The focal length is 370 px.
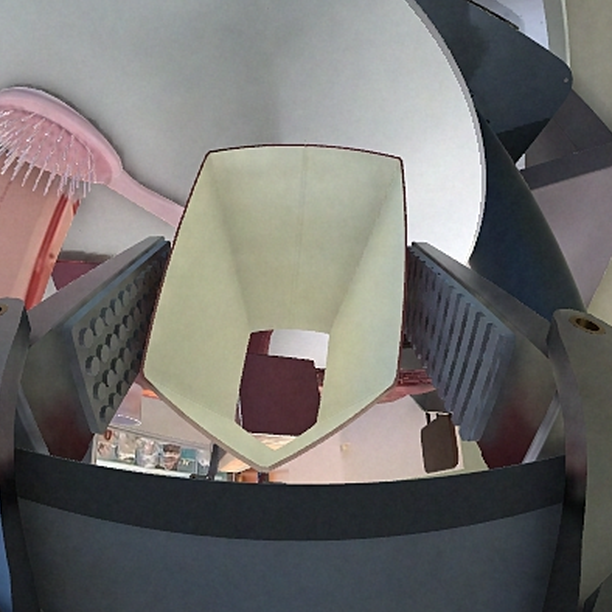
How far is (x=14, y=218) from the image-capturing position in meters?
0.178

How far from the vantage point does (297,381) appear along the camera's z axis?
265 mm

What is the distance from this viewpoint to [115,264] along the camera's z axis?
0.234ft

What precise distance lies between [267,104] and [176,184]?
82mm

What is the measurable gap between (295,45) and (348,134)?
0.208 ft

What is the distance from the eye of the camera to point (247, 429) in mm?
239

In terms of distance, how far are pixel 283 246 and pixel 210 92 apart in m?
0.101

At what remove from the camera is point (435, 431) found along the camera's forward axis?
4.593 feet

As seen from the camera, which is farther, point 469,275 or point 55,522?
point 469,275

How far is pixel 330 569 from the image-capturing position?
1.9 cm

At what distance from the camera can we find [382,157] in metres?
0.090

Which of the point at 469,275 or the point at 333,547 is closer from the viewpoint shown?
the point at 333,547

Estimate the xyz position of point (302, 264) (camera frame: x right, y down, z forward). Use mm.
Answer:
(-2, -17, 150)

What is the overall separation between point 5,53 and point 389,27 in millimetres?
195

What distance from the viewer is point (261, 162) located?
0.305ft

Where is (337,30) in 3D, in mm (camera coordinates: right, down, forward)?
(18, -129, 141)

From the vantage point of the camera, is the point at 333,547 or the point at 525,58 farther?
the point at 525,58
